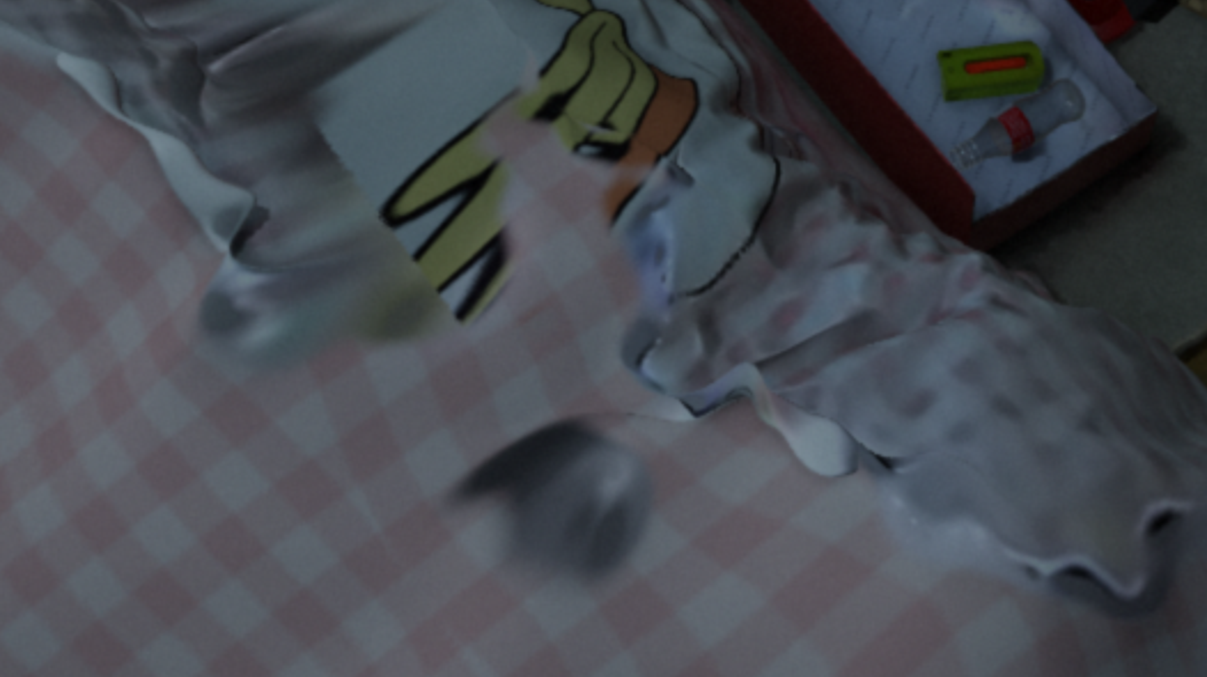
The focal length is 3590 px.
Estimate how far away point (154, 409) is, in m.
2.194
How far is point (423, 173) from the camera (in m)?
2.252
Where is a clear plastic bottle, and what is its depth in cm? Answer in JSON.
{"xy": [1015, 120], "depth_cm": 243.3}
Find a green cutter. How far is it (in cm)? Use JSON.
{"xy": [1003, 76], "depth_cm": 246.5}
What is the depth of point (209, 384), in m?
2.192
